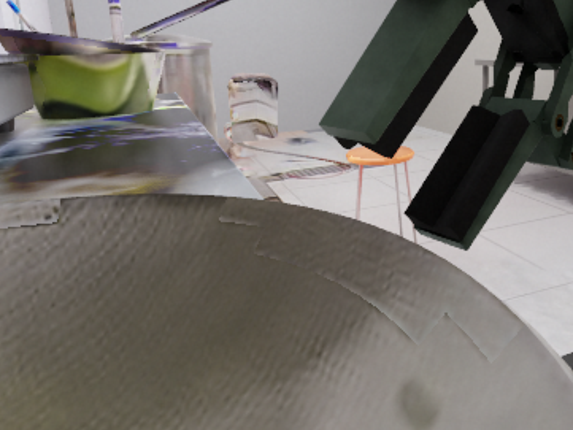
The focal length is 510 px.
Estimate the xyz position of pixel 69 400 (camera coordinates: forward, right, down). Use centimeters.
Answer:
(16.1, -5.7, 5.0)

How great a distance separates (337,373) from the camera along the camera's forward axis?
0.126m

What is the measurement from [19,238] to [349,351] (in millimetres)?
128

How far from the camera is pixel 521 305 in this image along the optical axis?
1.688 m

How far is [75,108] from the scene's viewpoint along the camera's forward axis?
0.888m

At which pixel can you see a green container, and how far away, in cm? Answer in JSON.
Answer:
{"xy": [81, 83], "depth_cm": 86.8}

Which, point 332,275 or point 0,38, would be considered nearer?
point 332,275

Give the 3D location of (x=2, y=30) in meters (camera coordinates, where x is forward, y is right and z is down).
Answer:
(0.840, -0.425, -0.286)

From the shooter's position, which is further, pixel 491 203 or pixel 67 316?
pixel 67 316

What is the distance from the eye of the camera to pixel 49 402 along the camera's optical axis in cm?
16.1

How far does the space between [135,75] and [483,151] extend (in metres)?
0.822

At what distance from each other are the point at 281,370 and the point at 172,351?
0.039 metres

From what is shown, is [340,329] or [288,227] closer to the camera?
[340,329]

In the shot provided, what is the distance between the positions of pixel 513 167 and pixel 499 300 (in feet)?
0.259

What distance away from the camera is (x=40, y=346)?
0.572ft

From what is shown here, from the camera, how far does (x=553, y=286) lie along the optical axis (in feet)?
5.848

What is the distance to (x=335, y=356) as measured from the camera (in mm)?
130

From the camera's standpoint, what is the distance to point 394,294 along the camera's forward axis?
128 mm
